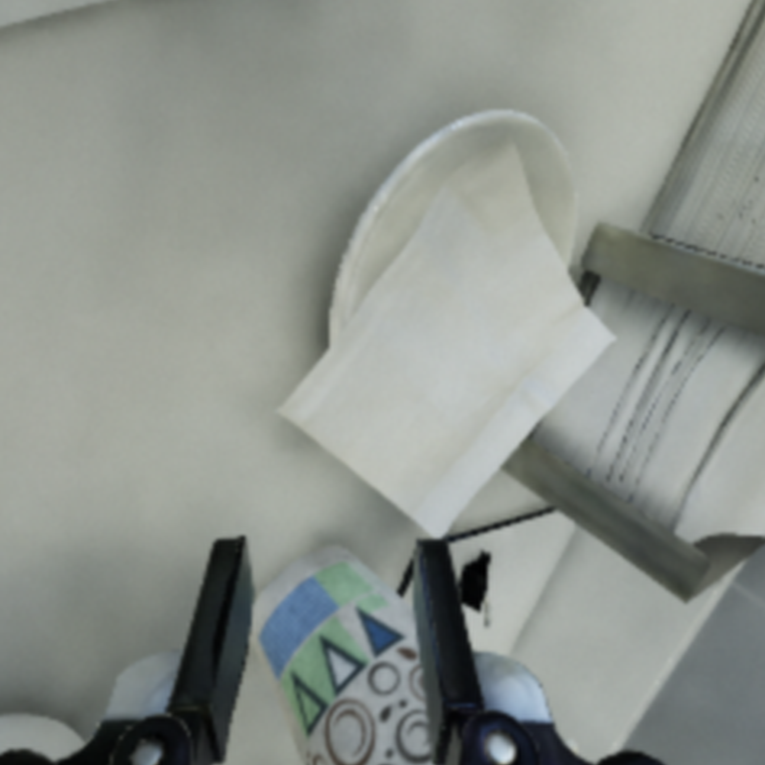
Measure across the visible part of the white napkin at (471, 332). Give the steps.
Real size ≈ 12.0 cm
Opposite edges: (358, 475), (548, 236)
Size in the image = sqrt((548 - 358)^2 + (475 - 236)^2) = 305 px
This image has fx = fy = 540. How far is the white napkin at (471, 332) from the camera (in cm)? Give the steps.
Depth = focal length * real size / size in the image = 540 * 12.0 / 305 = 21.2 cm
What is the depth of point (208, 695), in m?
0.093
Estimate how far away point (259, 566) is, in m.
0.227
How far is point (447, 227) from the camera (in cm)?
18.9
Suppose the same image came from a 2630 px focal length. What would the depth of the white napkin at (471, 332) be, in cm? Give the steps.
Depth = focal length * real size / size in the image = 2630 * 12.0 / 305 = 103.5 cm
